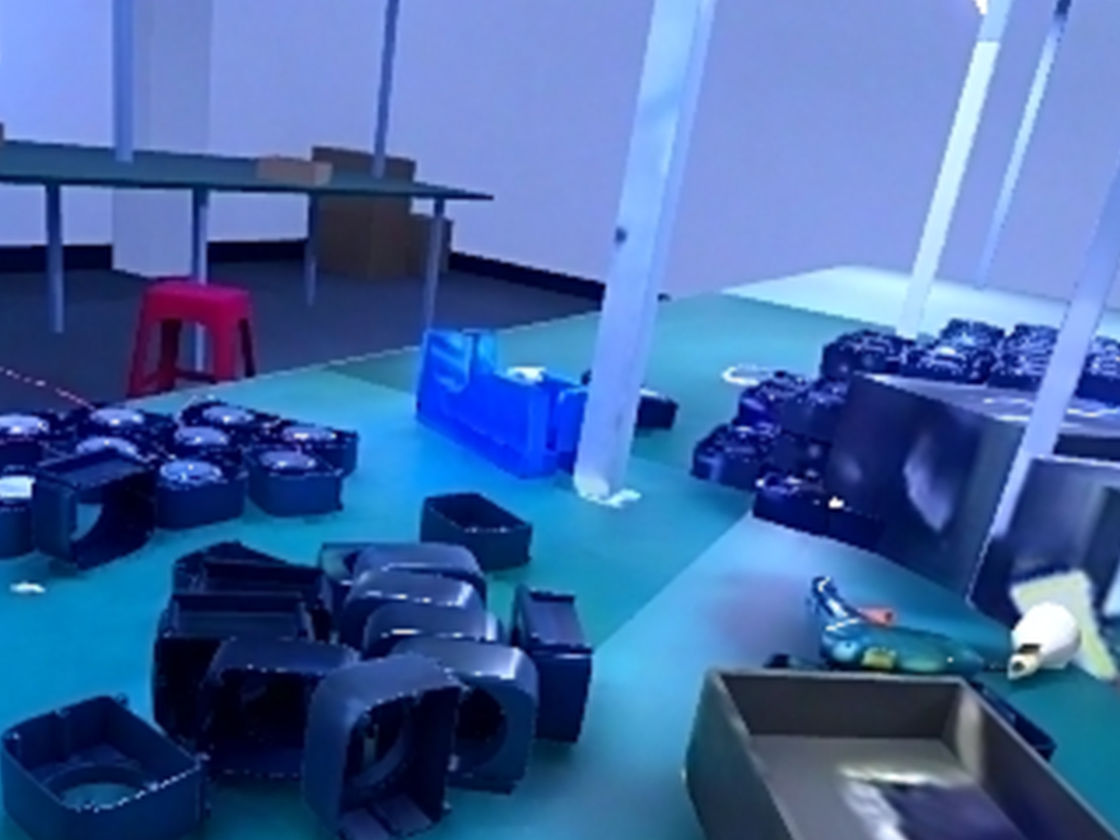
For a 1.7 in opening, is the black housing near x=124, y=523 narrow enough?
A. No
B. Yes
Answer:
A
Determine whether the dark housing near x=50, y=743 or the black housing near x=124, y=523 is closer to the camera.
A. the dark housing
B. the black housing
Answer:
A
